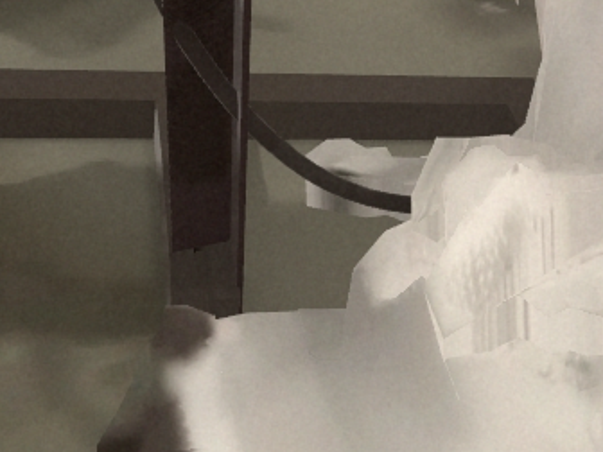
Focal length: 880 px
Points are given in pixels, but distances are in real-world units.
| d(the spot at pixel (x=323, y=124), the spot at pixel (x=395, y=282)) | 182 mm |
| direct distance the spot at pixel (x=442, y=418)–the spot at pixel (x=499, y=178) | 96 mm |
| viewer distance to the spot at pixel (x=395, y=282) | 380 mm |
